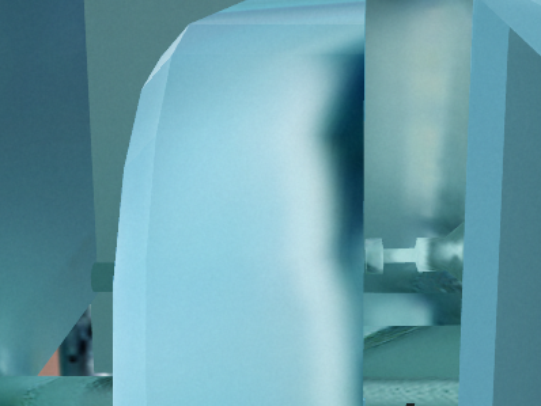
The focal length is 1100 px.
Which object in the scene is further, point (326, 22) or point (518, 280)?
point (518, 280)

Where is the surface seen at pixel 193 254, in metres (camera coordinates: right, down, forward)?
(-0.007, 0.005, 0.098)

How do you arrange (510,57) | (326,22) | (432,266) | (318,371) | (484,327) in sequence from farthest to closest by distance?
1. (432,266)
2. (484,327)
3. (510,57)
4. (326,22)
5. (318,371)

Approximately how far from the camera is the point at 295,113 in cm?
10.3

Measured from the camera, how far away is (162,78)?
0.109m

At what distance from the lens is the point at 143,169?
0.338 feet

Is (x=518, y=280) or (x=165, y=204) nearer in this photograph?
(x=165, y=204)

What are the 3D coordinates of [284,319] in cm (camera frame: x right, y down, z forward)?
(0.1, 1.0, 9.7)

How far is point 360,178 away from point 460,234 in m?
0.694

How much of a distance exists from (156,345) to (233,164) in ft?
0.057

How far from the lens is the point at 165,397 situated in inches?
3.87

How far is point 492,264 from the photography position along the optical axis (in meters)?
0.466

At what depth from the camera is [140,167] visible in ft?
0.340

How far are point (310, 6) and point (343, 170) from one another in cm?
6.3

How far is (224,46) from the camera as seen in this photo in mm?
112

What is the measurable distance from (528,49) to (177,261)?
0.368 m

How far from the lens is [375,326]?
845 mm

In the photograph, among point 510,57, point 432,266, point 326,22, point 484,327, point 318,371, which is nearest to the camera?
point 318,371

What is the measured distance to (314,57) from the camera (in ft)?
0.356

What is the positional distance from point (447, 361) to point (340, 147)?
698 millimetres

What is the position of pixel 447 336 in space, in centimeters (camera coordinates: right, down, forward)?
(13.3, 10.0, 82.2)

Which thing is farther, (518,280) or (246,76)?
(518,280)
